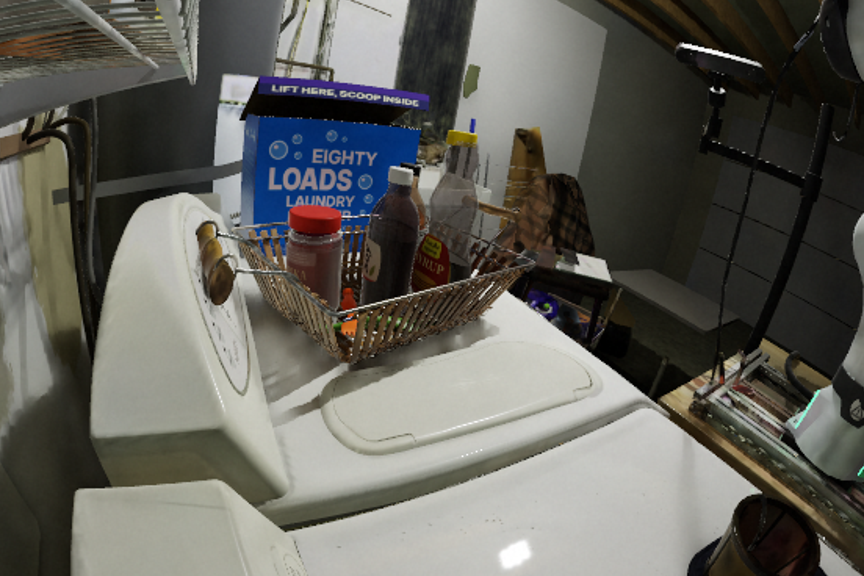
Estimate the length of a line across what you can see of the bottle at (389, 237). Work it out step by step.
Physical span ≈ 6.4 cm
Opposite edges: (366, 233), (417, 242)
Span in pixels = sqrt((417 - 366)^2 + (242 - 233)^2) = 52 px
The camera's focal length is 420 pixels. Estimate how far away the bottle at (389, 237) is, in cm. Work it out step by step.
Distance from the camera = focal length * physical span / span in pixels = 420 * 6.4 / 52 = 51.7 cm
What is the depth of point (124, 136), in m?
0.691
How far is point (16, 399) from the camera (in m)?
0.391
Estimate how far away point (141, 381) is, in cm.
21.3
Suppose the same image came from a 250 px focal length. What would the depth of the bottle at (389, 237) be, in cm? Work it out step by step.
Distance from the camera = focal length * physical span / span in pixels = 250 * 6.4 / 52 = 30.8 cm
